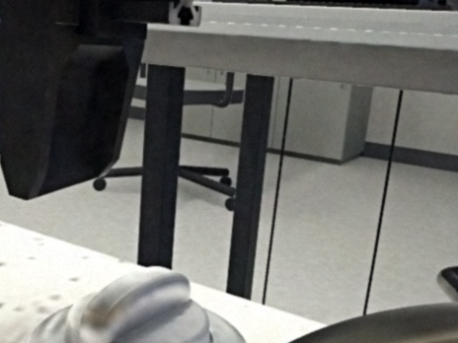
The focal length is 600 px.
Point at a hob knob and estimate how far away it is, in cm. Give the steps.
Position in the image: (166, 339)
Opposite edges: (66, 321), (209, 321)
Size in pixels = 209 - 66 = 143 px
Real size ~ 3.3 cm
Depth = focal length * real size / size in pixels = 600 * 3.3 / 143 = 13.8 cm
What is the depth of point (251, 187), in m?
0.984
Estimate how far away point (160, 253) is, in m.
0.772
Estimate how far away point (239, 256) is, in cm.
102.0
